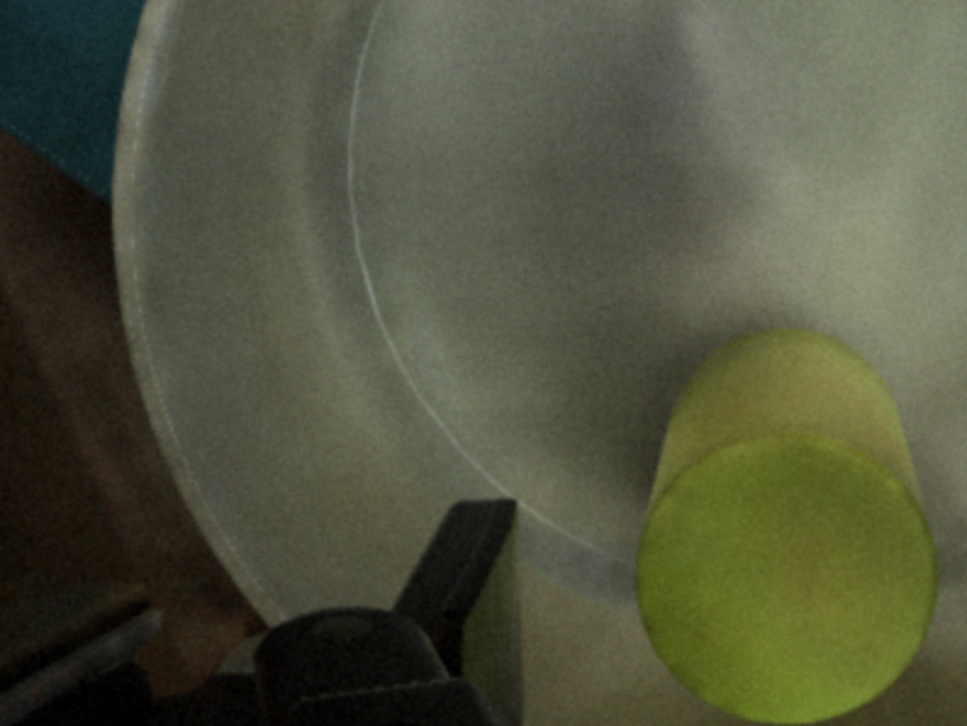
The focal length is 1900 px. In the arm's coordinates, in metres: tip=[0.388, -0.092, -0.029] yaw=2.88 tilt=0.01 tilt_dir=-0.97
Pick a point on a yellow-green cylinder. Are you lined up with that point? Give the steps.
Yellow-green cylinder: at (778, 605)
Where the gripper would land: (779, 577)
Gap right in the image ≈ 0.000 m
Gap up in the image ≈ -0.003 m
Image right, in the arm's axes = (cos(yaw), sin(yaw)) = (cos(2.88), sin(2.88)) = (-0.966, 0.259)
Image up, in the arm's axes = (-sin(yaw), cos(yaw)) = (-0.259, -0.966)
Move = gap right × image right + gap up × image up = 0.000 × (-0.966, 0.259) + (-0.003) × (-0.259, -0.966) = (0.001, 0.003) m
New position = tip + move = (0.388, -0.092) + (0.001, 0.003) = (0.389, -0.089) m
Length of the move = √(0.001² + 0.003²) = 0.003 m
Lined up (within 0.02 m)? 0.003 < 0.02, so yes
